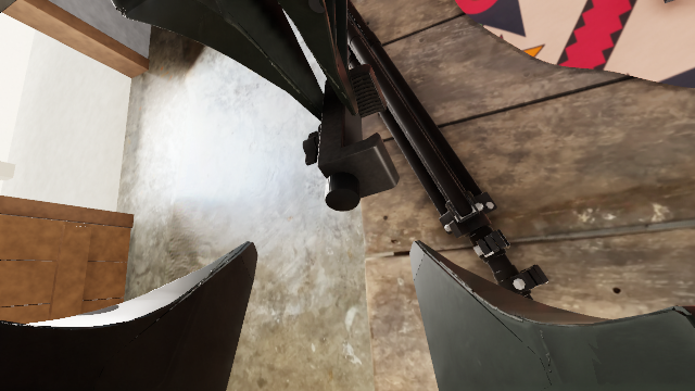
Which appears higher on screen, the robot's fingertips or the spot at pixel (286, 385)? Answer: The robot's fingertips
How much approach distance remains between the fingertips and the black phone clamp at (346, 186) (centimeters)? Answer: 2.0 centimeters
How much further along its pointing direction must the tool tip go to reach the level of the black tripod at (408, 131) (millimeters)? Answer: 203 millimeters
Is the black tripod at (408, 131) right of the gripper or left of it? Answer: Right
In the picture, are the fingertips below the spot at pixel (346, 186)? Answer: Yes
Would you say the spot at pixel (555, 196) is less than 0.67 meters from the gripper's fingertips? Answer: Yes
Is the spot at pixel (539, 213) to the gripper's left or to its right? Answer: Right
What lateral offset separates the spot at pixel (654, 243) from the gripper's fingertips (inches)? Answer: Right 11.0 inches
